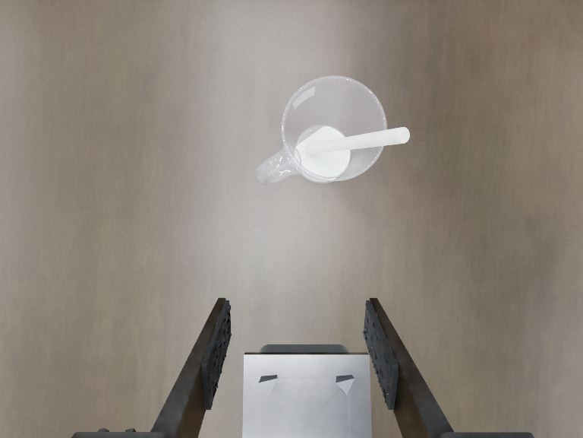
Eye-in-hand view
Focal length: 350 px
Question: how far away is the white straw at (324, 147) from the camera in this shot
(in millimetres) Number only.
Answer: 327

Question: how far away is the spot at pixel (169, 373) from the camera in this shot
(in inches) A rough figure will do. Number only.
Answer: 15

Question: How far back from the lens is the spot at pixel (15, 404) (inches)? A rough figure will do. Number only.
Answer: 15

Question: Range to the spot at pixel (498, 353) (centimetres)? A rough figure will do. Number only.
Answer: 37

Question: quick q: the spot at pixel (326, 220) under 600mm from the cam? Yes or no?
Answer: yes

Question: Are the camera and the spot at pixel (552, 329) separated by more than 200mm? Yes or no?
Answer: yes

